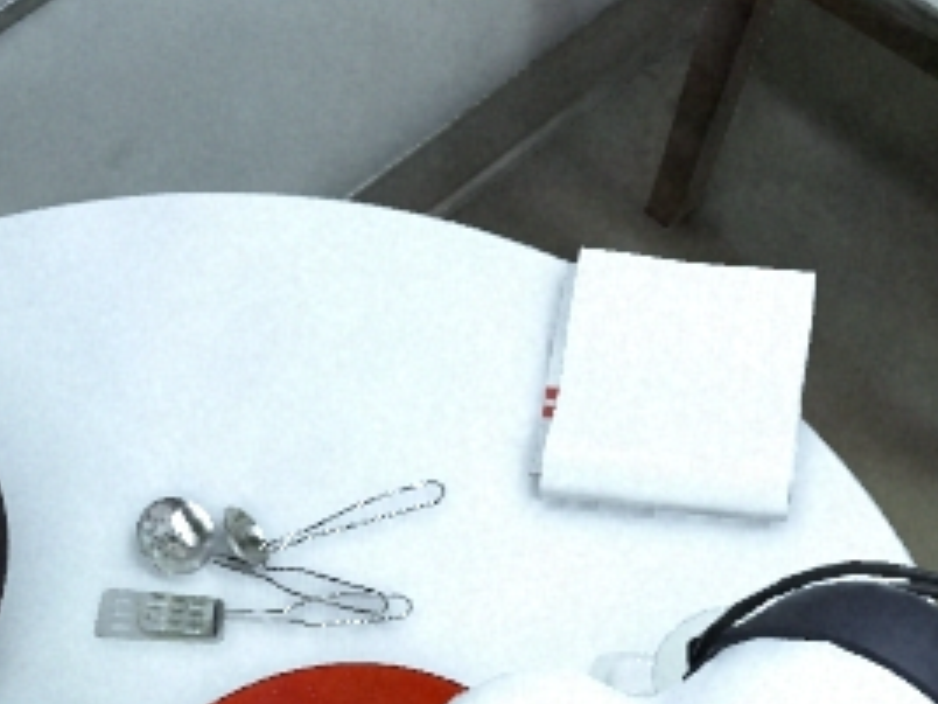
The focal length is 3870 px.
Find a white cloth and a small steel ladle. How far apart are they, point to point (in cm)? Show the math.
White cloth: at (642, 422), depth ≈ 221.3 cm
Small steel ladle: at (243, 544), depth ≈ 217.8 cm
Offset in the image plane ≈ 23.2 cm
Depth offset = 221.3 − 217.8 = 3.5 cm
Distance = √(offset in the image plane² + depth offset²) = √(23.2² + 3.5²) = 23.5 cm
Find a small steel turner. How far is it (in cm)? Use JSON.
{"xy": [211, 621], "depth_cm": 215.1}
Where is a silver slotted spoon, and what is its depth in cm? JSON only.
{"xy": [183, 565], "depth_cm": 217.0}
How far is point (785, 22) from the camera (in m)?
3.38
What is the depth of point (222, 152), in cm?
296.4
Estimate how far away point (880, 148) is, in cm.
329.9
